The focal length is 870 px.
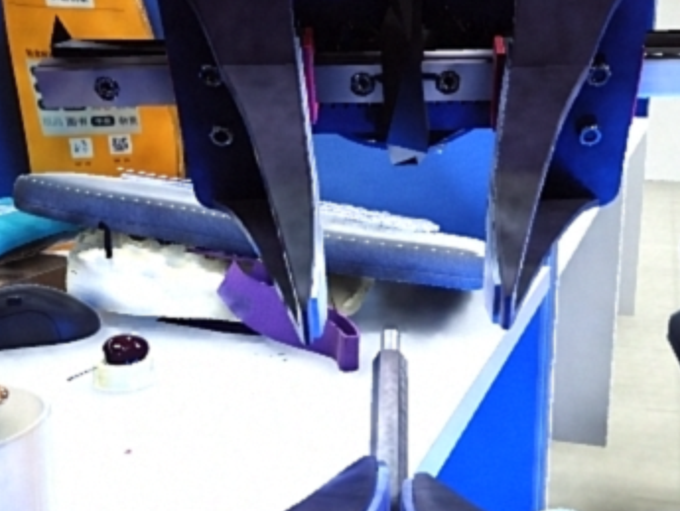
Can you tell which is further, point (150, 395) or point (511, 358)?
point (511, 358)

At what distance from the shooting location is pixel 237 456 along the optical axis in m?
0.498

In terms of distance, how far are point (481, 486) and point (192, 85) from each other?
90.0 centimetres

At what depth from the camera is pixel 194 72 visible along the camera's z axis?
197mm

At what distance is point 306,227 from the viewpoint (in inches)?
5.94

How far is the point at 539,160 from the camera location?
156mm

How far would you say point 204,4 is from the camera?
0.182 metres

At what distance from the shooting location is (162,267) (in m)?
0.724

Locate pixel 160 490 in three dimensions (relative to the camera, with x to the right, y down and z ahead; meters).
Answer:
(-0.094, 0.123, 0.462)

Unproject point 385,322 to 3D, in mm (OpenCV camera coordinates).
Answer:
(39, 58, 743)

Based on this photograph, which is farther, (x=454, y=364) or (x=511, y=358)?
(x=511, y=358)

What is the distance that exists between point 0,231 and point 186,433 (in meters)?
0.384

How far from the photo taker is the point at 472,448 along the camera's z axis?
1.013 meters

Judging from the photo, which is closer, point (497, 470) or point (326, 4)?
point (326, 4)

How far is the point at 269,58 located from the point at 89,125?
33.38 inches

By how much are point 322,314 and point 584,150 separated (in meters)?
0.088

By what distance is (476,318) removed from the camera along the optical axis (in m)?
0.750
